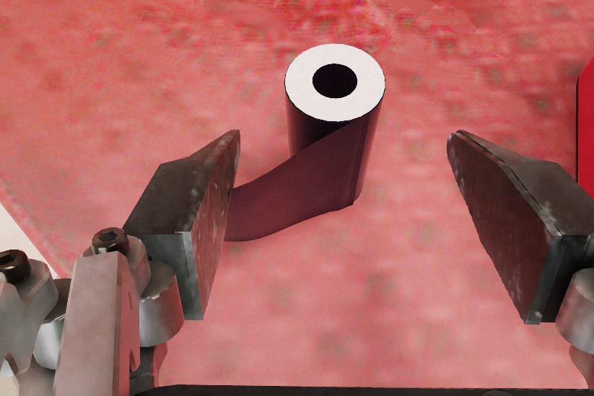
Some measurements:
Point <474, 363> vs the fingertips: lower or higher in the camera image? lower
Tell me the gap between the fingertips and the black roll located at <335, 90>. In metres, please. 0.020 m
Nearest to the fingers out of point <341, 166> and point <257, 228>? point <341, 166>
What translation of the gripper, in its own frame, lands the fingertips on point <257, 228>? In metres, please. left 0.027 m, then down 0.037 m, then forward 0.007 m
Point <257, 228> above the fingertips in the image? no
